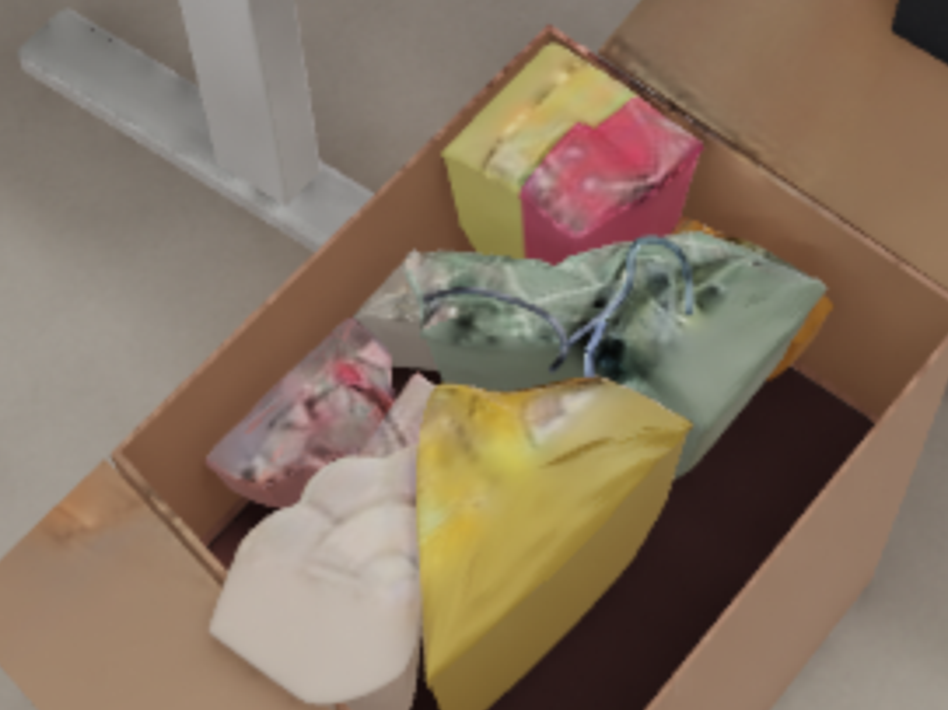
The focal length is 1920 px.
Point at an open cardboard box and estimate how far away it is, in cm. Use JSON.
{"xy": [799, 99], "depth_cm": 123.2}
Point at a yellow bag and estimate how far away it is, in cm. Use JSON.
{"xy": [505, 571], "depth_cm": 105.3}
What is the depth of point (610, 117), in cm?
123.6
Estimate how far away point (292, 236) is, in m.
1.665
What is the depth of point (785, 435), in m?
1.298
